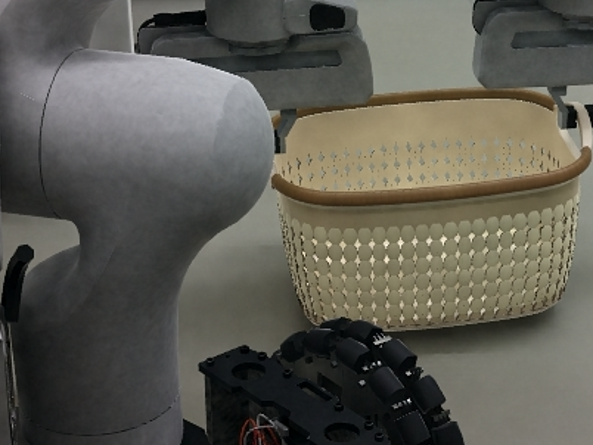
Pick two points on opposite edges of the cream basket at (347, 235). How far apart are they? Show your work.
True span ≈ 26.7 cm
Edge pixels: (280, 221), (579, 196)
Apparent span = √((579 − 280)² + (221 − 196)²) = 300 px
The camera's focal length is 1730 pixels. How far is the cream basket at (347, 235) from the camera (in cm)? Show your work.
Distance = focal length × true span ÷ apparent span = 1730 × 26.7 ÷ 300 = 154.0 cm
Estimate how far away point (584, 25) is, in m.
1.529
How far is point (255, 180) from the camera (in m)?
1.067
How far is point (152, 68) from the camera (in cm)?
106.2
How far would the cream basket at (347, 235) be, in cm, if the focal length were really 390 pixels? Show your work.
Distance = focal length × true span ÷ apparent span = 390 × 26.7 ÷ 300 = 34.7 cm
